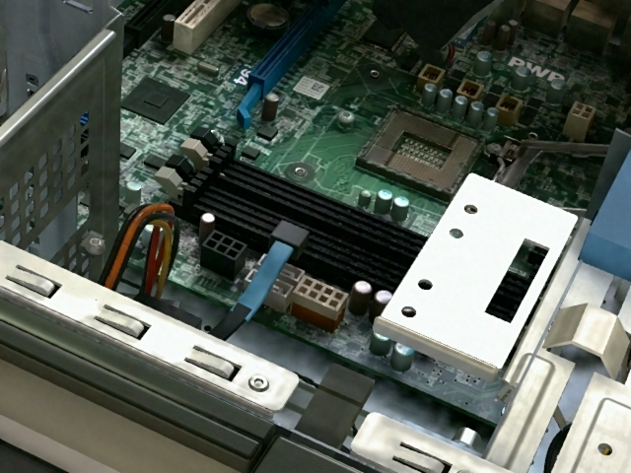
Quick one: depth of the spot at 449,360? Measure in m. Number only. 0.311
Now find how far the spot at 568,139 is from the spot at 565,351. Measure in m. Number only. 0.115
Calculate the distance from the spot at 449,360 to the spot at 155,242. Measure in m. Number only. 0.158
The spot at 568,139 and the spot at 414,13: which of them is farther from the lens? spot at 568,139
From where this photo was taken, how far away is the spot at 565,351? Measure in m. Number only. 0.527
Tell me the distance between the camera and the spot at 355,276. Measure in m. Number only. 0.517
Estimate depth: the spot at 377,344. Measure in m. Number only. 0.498
